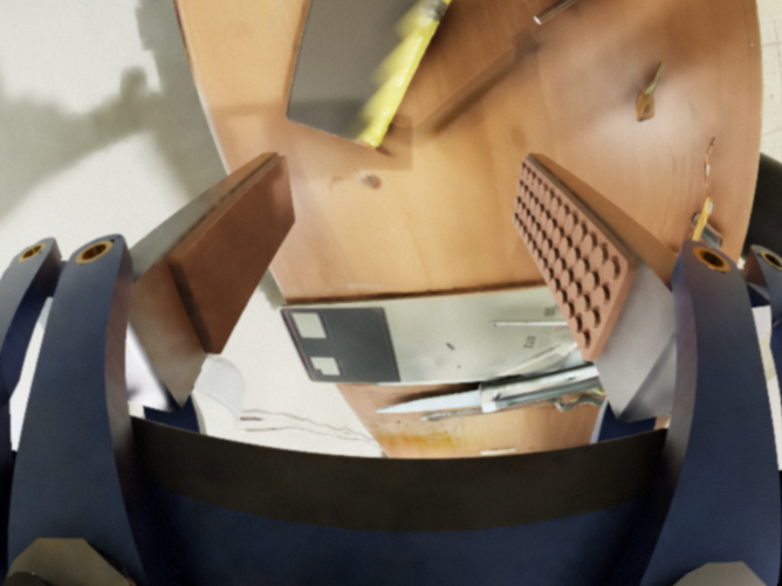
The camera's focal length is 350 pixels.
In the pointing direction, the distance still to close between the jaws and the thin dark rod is four centimetres.
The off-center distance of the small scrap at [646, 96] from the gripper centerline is ten centimetres to the right.
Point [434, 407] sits sixteen centimetres from the gripper's fingertips.
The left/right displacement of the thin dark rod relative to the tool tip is five centimetres to the right.
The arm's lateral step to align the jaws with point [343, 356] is three centimetres to the left.
